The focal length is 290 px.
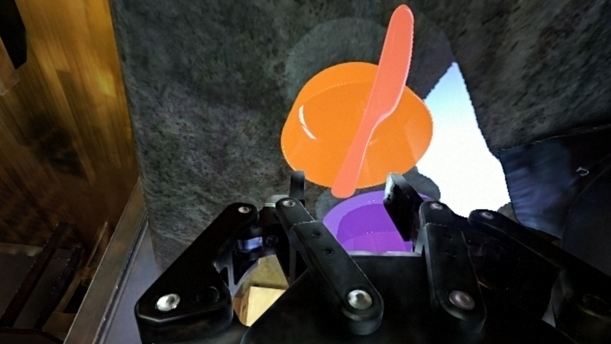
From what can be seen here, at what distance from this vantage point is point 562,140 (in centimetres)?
29.5

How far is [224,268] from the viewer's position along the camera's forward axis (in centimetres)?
9.9

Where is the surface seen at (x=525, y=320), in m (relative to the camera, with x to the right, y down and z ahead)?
(0.056, 0.038, 0.076)

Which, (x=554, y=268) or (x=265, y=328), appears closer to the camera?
(x=265, y=328)

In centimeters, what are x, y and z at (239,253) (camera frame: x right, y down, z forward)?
(-2.8, 3.4, 11.9)

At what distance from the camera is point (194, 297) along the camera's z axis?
0.074 meters

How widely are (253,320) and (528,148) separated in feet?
1.789

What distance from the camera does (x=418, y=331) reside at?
7.1 cm

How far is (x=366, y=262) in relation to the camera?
93mm

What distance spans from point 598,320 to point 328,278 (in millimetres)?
69

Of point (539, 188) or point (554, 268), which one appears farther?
point (539, 188)

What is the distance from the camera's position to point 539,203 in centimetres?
38.4

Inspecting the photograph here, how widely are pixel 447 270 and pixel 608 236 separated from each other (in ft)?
1.108

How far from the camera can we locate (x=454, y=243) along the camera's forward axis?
0.308 feet

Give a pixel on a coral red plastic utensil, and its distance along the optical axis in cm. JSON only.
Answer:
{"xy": [395, 40], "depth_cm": 16.3}

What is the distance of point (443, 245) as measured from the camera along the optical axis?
0.093 m

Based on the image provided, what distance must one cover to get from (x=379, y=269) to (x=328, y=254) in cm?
1.7

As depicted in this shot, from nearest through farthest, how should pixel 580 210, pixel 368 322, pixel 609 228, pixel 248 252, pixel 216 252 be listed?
pixel 368 322, pixel 216 252, pixel 248 252, pixel 609 228, pixel 580 210
